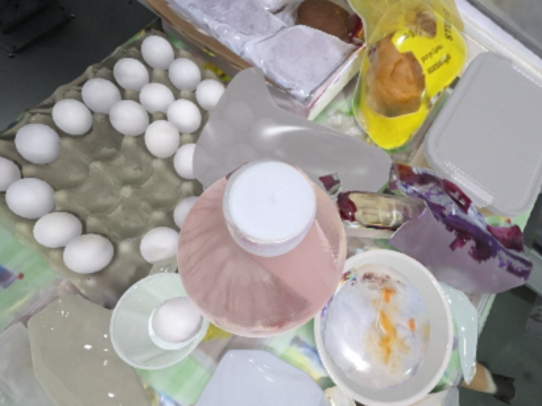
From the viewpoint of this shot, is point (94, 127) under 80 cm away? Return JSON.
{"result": true}
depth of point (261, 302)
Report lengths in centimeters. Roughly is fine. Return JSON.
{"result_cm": 22}
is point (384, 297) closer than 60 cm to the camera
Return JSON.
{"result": true}
